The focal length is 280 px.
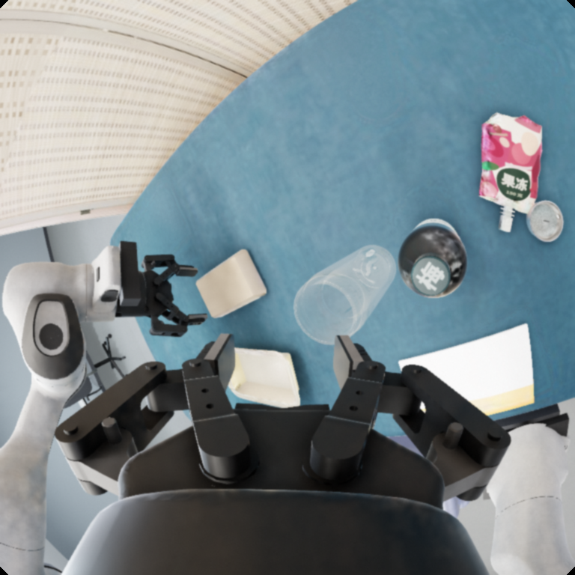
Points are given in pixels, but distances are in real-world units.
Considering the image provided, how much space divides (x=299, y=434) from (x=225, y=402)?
0.023 m

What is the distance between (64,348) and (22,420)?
16.6cm

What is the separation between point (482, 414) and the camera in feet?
0.222

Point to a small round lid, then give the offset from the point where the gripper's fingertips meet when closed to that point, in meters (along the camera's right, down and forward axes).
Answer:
(543, 215), offset (0.320, -0.126, 0.079)

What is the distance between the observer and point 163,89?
20.15 inches

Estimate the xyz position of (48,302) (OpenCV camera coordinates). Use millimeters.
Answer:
(-296, 19, 251)

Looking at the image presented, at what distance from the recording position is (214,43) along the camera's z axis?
17.46 inches

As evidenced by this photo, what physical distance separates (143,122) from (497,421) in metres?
1.017

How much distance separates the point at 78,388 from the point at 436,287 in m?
0.496

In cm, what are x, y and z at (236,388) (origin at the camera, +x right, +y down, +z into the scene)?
(-11.6, 22.7, 58.9)

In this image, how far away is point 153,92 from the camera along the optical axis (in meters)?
0.499

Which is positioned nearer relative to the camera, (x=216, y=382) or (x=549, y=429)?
(x=216, y=382)

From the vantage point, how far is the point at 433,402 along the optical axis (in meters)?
0.081

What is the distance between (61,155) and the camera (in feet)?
1.450

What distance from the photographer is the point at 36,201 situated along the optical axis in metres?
0.470

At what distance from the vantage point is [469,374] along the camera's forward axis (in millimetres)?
343

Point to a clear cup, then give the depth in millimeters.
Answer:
(335,297), 323 millimeters

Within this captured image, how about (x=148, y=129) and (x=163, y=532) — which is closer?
(x=163, y=532)

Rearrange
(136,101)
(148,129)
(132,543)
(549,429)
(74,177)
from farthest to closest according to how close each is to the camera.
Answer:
1. (148,129)
2. (74,177)
3. (136,101)
4. (549,429)
5. (132,543)
